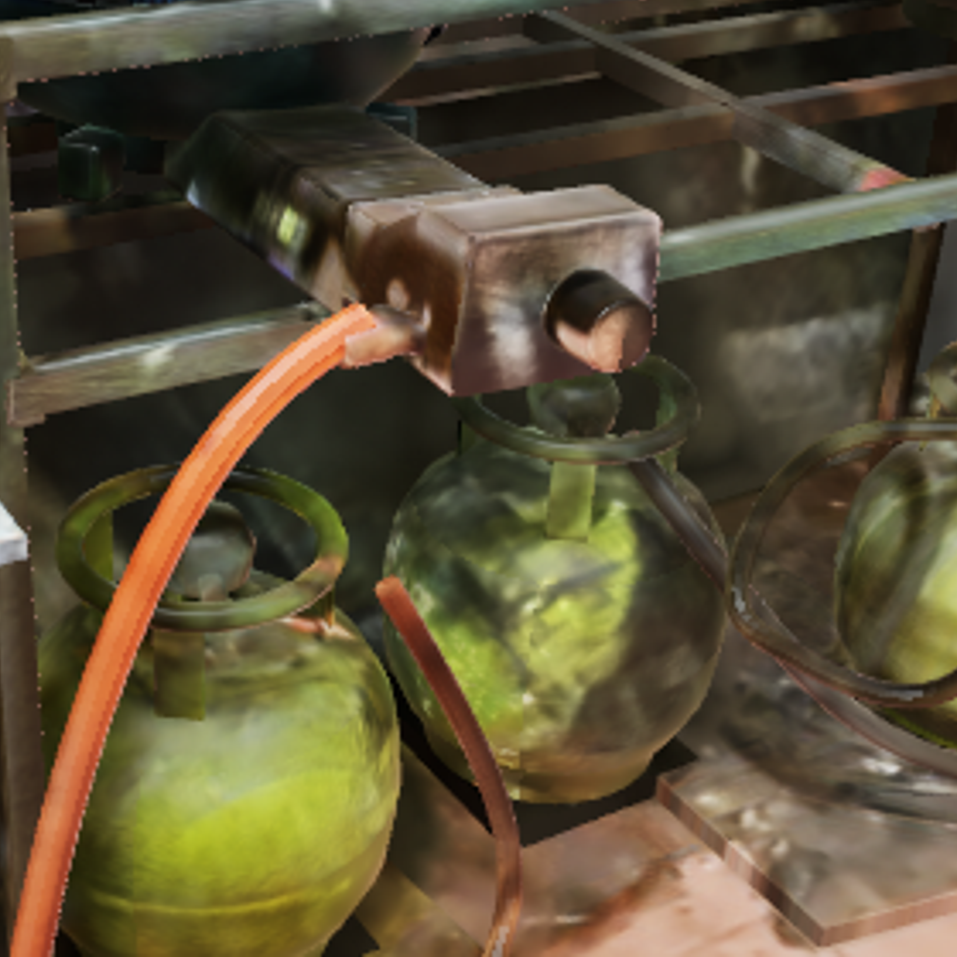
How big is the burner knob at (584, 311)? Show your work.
Physical span ≈ 4.4 cm
Endpoints: (553, 287), (641, 354)
Span in the image = √((641 - 553)² + (354 - 287)²) = 111 px
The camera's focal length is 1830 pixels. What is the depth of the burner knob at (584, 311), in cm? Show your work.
Distance from the camera = focal length · physical span / span in the image = 1830 · 4.4 / 111 = 72.5 cm
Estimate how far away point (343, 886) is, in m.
1.14
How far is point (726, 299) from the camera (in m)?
1.71
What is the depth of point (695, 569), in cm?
130.9
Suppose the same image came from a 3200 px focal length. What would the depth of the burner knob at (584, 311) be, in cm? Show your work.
Distance from the camera = focal length · physical span / span in the image = 3200 · 4.4 / 111 = 126.8 cm
